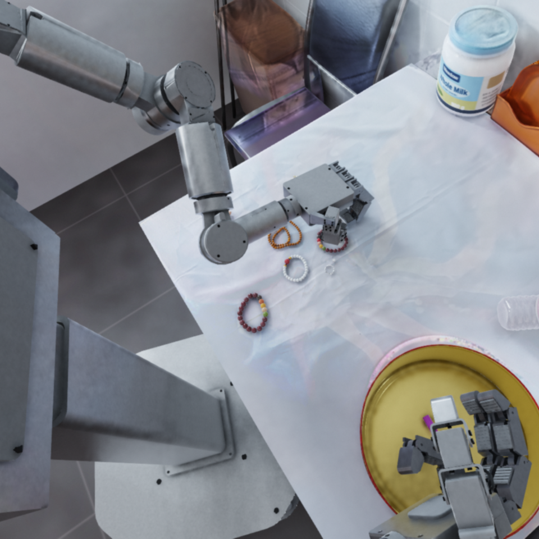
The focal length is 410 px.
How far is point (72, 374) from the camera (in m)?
0.498
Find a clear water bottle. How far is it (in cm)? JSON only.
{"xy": [528, 312], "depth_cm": 69.4}
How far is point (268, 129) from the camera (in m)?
1.472
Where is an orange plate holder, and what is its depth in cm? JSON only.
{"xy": [507, 116], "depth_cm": 92.4}
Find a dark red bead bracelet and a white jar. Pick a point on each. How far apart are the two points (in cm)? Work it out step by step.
Dark red bead bracelet: pixel (241, 318), depth: about 79.5 cm
White jar: pixel (470, 80), depth: about 89.0 cm
Offset in the image plane: about 70.3 cm
Depth offset = 89.0 - 79.5 = 9.5 cm
Straight-line distance = sqrt(offset in the image plane^2 + depth offset^2) = sqrt(70.3^2 + 9.5^2) = 70.9 cm
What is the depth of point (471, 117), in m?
0.982
